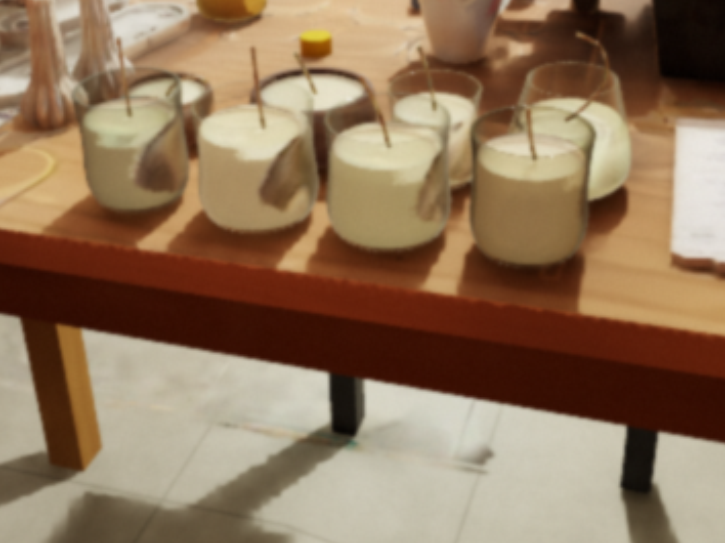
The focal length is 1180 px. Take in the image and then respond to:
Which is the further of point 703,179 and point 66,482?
point 66,482

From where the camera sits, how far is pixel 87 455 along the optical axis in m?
1.78

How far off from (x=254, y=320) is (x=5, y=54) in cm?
40.7

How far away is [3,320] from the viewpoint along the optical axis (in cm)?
213.7

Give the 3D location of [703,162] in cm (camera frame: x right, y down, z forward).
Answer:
(23.4, -7.5, 82.2)

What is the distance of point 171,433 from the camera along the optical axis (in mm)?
1857

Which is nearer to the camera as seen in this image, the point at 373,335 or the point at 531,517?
the point at 373,335

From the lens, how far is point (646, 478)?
1.71 m

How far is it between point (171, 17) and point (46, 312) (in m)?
0.36

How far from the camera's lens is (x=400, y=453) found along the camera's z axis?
5.930 feet

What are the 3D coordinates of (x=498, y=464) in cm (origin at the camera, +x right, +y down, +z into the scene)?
(20.3, 28.8, 178.5)

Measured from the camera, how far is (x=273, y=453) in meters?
1.81

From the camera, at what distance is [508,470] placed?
5.816ft

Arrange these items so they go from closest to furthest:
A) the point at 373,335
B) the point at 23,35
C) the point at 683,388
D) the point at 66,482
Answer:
the point at 683,388 → the point at 373,335 → the point at 23,35 → the point at 66,482

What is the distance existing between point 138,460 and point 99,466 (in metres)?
0.06

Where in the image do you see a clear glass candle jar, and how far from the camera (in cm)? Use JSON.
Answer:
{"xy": [547, 201], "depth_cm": 68.9}

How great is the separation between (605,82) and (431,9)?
0.777ft

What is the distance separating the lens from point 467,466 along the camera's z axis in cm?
178.2
